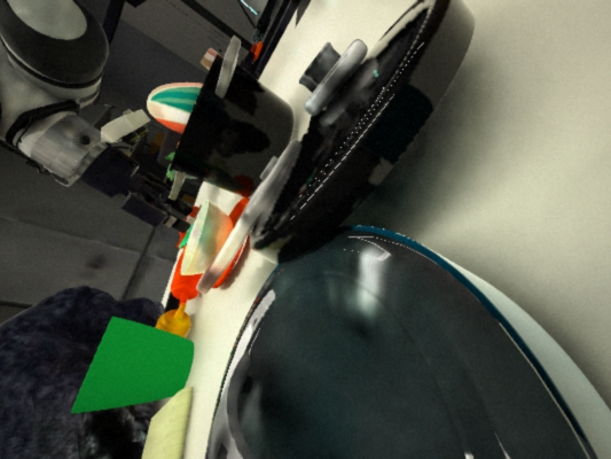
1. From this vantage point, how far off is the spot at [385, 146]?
6cm
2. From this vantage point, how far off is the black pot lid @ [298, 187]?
8cm
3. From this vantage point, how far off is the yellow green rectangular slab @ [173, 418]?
21cm
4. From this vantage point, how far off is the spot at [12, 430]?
21cm
